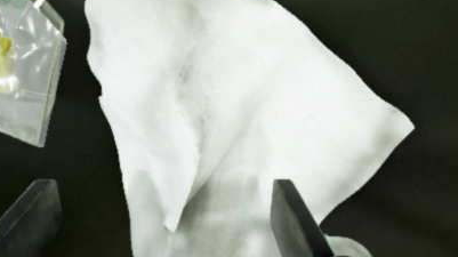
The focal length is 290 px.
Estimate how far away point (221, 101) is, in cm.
12.5
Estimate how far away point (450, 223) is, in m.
0.15
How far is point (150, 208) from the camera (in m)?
0.14
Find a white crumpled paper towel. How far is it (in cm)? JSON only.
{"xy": [203, 187], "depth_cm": 13.8}
